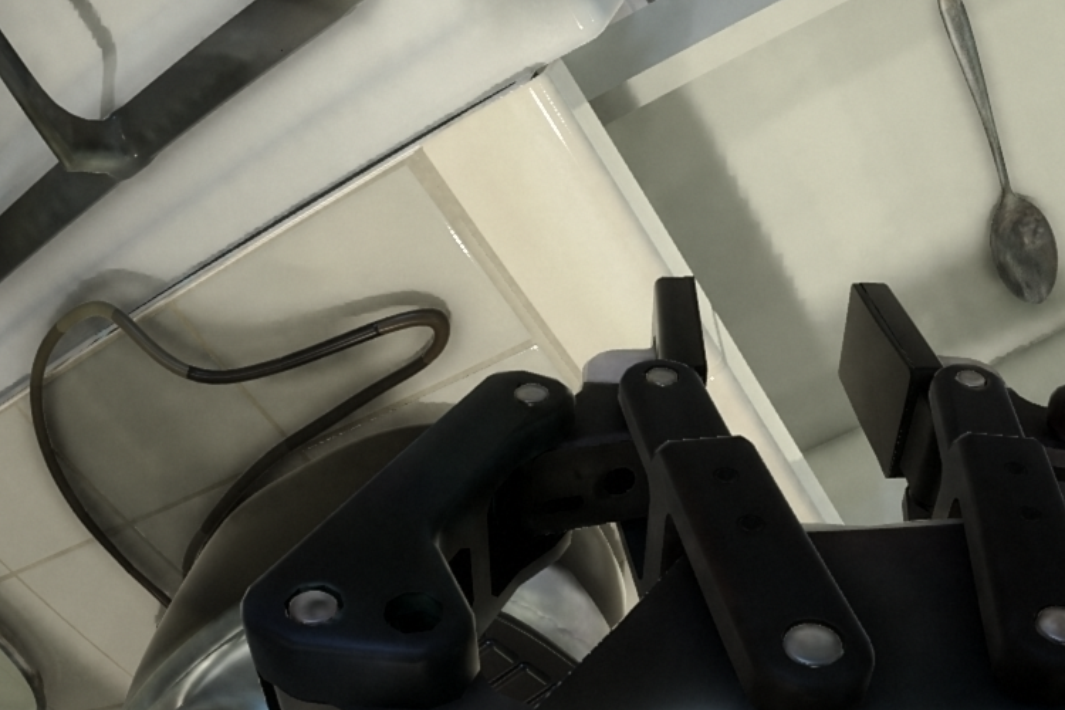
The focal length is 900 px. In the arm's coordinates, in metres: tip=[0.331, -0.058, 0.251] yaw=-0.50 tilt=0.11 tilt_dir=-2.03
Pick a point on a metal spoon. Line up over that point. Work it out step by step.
Metal spoon: pixel (1034, 266)
Where the gripper would land: (696, 57)
Gap right in the image ≈ 0.216 m
Gap up in the image ≈ -0.132 m
Image right, in the arm's axes = (cos(yaw), sin(yaw)) = (cos(-0.50), sin(-0.50)) = (0.878, -0.479)
Image up, in the arm's axes = (-sin(yaw), cos(yaw)) = (0.479, 0.878)
Move = gap right · image right + gap up · image up = 0.216 · (0.878, -0.479) + (-0.132) · (0.479, 0.878) = (0.126, -0.219) m
Goal = tip + move = (0.331, -0.058) + (0.126, -0.219) = (0.457, -0.277) m
Length of the move = √(0.126² + (-0.219)²) = 0.253 m
Already lined up (within 0.02 m)? 0.253 ≥ 0.02, so no
